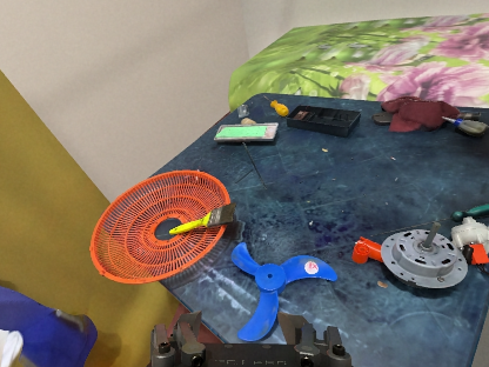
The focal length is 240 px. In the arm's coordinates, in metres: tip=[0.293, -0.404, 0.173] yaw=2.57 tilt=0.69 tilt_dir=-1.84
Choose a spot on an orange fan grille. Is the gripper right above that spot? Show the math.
Orange fan grille: at (94, 257)
Where the gripper would land: (263, 357)
Error right in the picture: about -0.327 m
Error up in the picture: about 0.187 m
Picture right, in the arm's axes = (cos(yaw), sin(yaw)) = (cos(2.57), sin(2.57)) = (-0.841, 0.541)
Picture up, in the arm's axes = (-sin(yaw), cos(yaw)) = (-0.541, -0.841)
Move = error right * picture right + error up * picture up = -0.327 * (-0.841, 0.541) + 0.187 * (-0.541, -0.841) = (0.174, -0.334) m
Target = tip + move = (0.293, -0.404) + (0.174, -0.334) = (0.467, -0.738) m
Length of the move = sqrt(0.174^2 + (-0.334)^2) = 0.377 m
Lined up (within 0.02 m)? 0.377 >= 0.02, so no
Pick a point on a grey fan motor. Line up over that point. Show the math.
Grey fan motor: at (430, 260)
Where the gripper would land: (263, 357)
Error right in the picture: about 0.236 m
Error up in the picture: about 0.092 m
Picture right, in the arm's axes = (cos(yaw), sin(yaw)) = (cos(2.57), sin(2.57)) = (-0.841, 0.541)
Picture up, in the arm's axes = (-sin(yaw), cos(yaw)) = (-0.541, -0.841)
Move = error right * picture right + error up * picture up = 0.236 * (-0.841, 0.541) + 0.092 * (-0.541, -0.841) = (-0.248, 0.050) m
Target = tip + move = (0.293, -0.404) + (-0.248, 0.050) = (0.045, -0.354) m
Length of the move = sqrt((-0.248)^2 + 0.050^2) = 0.253 m
Lined up to begin with (within 0.02 m)? 0.253 >= 0.02, so no
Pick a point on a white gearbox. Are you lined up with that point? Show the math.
White gearbox: at (474, 251)
Where the gripper would land: (263, 357)
Error right in the picture: about 0.315 m
Error up in the picture: about 0.118 m
Picture right, in the arm's axes = (cos(yaw), sin(yaw)) = (cos(2.57), sin(2.57)) = (-0.841, 0.541)
Picture up, in the arm's axes = (-sin(yaw), cos(yaw)) = (-0.541, -0.841)
Move = error right * picture right + error up * picture up = 0.315 * (-0.841, 0.541) + 0.118 * (-0.541, -0.841) = (-0.329, 0.071) m
Target = tip + move = (0.293, -0.404) + (-0.329, 0.071) = (-0.036, -0.333) m
Length of the move = sqrt((-0.329)^2 + 0.071^2) = 0.337 m
Lined up (within 0.02 m)? 0.337 >= 0.02, so no
